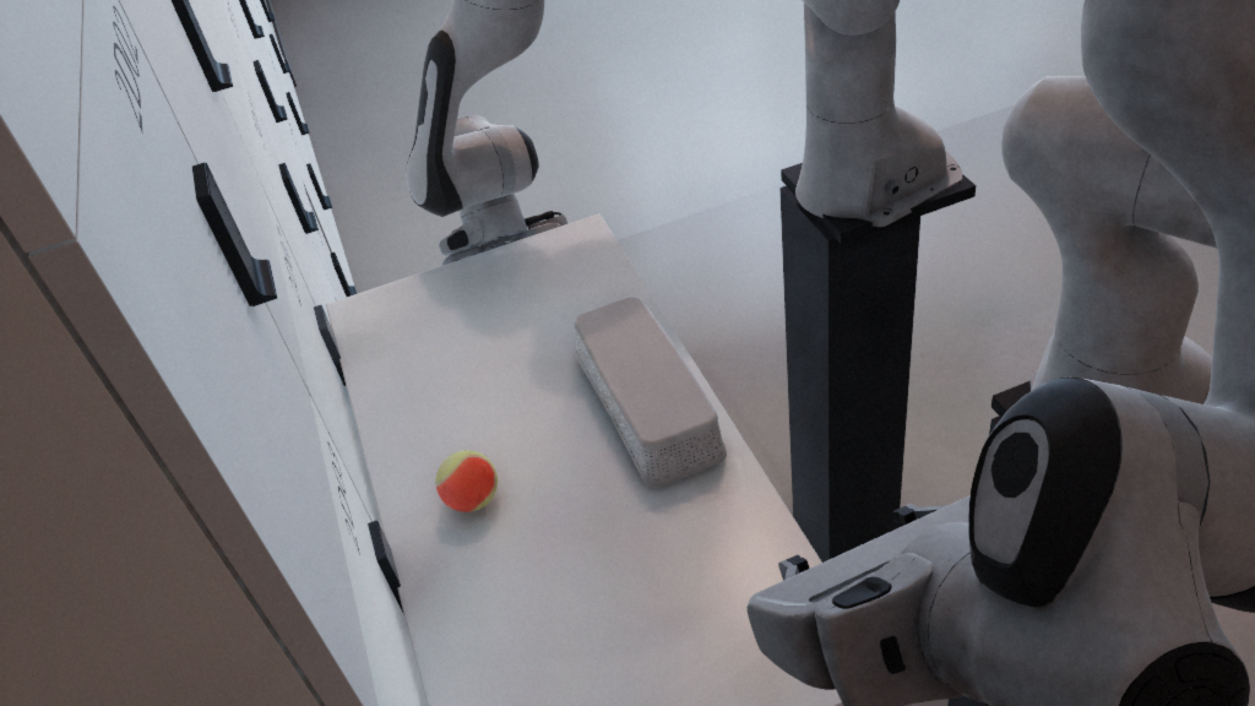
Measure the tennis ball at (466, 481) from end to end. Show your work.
True span ≈ 6.5 cm
Edges: (466, 450), (466, 512)
Span in pixels = 512 - 450 = 62 px
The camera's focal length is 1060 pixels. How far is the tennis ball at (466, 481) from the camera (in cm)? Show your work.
Distance from the camera = focal length * true span / span in pixels = 1060 * 6.5 / 62 = 111.1 cm
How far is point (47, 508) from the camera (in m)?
0.50
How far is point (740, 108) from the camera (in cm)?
308.8
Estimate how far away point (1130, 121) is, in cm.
52.8
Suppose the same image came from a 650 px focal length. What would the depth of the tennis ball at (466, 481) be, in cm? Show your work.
Distance from the camera = focal length * true span / span in pixels = 650 * 6.5 / 62 = 68.1 cm
